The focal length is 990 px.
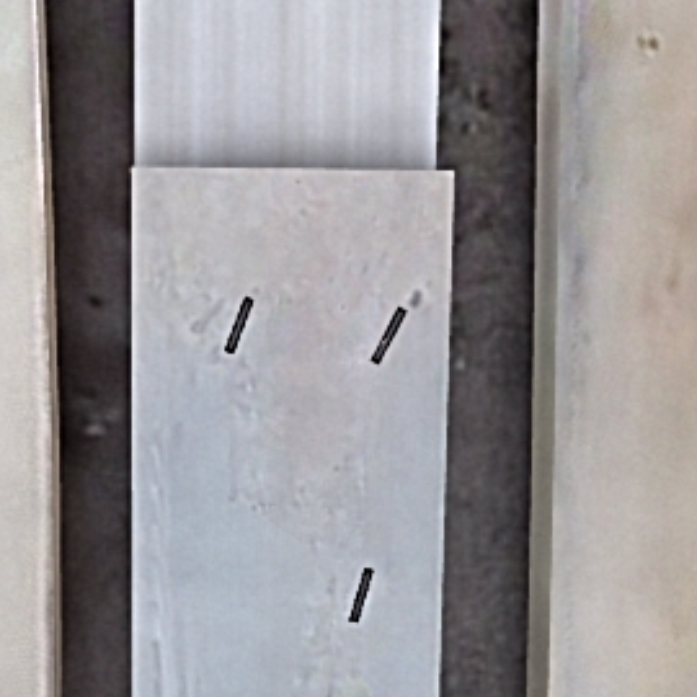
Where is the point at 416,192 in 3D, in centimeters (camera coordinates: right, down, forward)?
(1.5, -3.7, 23.7)

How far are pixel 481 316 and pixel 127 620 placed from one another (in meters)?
0.146

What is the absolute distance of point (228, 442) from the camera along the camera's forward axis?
0.771ft

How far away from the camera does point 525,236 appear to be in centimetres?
31.5

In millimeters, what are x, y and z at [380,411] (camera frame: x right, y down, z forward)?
(7, 15, 240)

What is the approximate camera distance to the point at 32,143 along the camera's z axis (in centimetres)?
24.9

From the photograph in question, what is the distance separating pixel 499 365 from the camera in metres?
0.317

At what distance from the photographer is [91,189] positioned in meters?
0.291

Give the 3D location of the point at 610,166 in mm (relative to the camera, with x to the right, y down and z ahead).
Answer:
(69, -49, 275)

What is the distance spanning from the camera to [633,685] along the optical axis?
0.946 ft

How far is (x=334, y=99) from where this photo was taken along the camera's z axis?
24.9 centimetres

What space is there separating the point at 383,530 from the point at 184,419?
2.18 inches

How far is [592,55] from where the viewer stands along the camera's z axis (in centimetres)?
27.1

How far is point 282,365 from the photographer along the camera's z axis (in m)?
0.235
